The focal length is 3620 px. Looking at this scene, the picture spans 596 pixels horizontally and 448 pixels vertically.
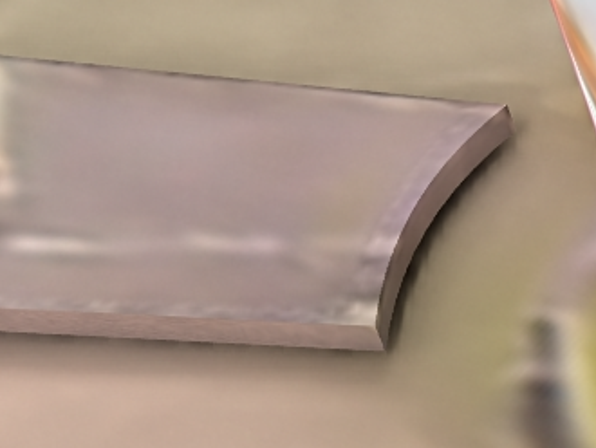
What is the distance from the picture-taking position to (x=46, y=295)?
14.96 inches

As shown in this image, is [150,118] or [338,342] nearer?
[338,342]

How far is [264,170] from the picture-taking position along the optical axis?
1.255 feet

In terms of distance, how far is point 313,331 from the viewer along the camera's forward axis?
0.37 meters

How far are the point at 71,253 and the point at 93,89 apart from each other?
2.4 cm

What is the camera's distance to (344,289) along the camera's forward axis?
0.37 meters

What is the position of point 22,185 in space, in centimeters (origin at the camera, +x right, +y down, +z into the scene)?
(-3.0, -0.4, 39.3)

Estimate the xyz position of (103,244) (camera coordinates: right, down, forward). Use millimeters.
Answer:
(-21, 2, 383)

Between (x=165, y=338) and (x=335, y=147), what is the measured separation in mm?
27

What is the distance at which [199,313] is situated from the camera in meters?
0.37

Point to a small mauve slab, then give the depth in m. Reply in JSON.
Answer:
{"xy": [73, 145], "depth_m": 0.394}

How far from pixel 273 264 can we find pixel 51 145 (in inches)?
1.40

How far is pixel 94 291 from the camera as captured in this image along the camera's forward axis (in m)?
0.38

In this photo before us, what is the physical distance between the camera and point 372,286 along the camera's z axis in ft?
1.20

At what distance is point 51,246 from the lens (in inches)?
15.15

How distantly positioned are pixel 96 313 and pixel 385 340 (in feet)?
0.10
